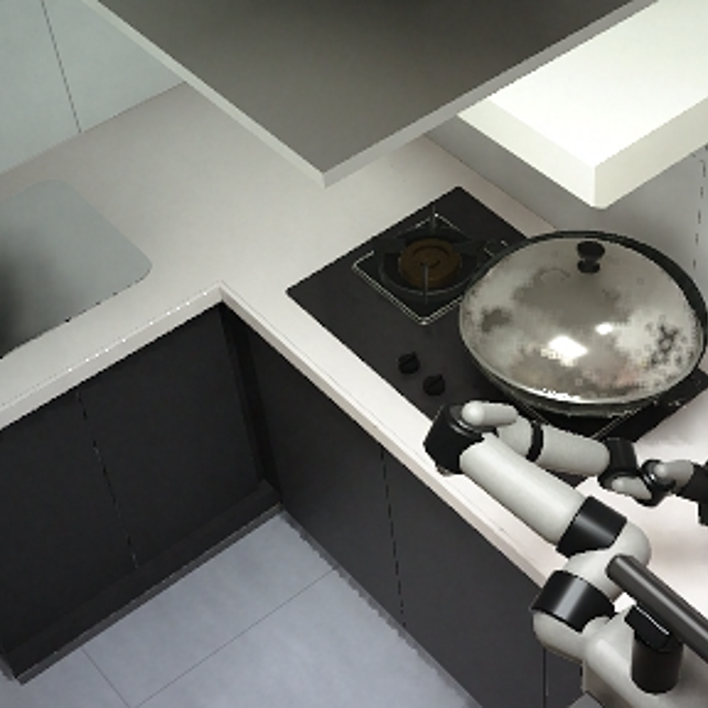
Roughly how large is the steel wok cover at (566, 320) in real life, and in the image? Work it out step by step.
Actual span: about 40.1 cm
Endpoints: (460, 320), (697, 320)
Span in pixels = 697 - 460 = 237 px
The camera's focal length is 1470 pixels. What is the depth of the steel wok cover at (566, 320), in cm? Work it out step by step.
Depth = focal length * actual span / span in pixels = 1470 * 40.1 / 237 = 248.7 cm
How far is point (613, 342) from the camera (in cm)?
236.6
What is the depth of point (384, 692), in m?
3.219
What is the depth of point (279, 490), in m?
3.491
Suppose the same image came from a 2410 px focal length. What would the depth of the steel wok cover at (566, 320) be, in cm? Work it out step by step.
Depth = focal length * actual span / span in pixels = 2410 * 40.1 / 237 = 407.8 cm
